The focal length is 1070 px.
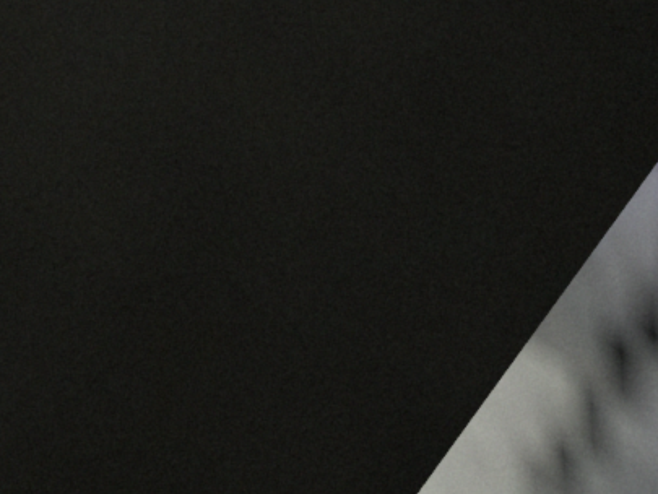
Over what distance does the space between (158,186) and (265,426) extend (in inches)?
12.27

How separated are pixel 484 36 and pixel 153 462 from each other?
643mm

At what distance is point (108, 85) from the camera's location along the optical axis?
1159 millimetres

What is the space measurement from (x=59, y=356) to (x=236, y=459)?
0.794 ft

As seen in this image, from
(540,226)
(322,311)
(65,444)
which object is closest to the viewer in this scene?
(65,444)

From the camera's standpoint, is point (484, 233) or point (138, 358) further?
point (484, 233)

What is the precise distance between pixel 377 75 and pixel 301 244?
0.722 ft

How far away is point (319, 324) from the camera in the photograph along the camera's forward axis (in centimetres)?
127.4

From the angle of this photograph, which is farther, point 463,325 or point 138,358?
point 463,325

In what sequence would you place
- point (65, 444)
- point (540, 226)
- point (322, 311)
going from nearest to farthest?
point (65, 444), point (322, 311), point (540, 226)

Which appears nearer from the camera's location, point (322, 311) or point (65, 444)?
point (65, 444)

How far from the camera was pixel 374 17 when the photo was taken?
4.120 feet

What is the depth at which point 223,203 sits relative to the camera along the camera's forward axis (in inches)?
47.94

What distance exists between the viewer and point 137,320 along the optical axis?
1.20m

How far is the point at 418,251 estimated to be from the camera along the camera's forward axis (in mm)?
1308

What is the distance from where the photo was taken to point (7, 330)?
1.15 meters

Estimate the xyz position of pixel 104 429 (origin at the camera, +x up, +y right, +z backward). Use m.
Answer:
(-0.205, -0.251, -1.199)

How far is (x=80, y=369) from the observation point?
3.880 feet

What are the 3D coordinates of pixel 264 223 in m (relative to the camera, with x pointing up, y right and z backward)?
(0.027, -0.075, -1.237)

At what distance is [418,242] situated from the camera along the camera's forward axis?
4.287 feet

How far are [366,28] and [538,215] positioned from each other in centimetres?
32.8

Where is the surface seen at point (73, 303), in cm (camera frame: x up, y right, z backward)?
(-6.2, -28.0, -117.2)

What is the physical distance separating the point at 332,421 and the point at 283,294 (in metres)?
0.17
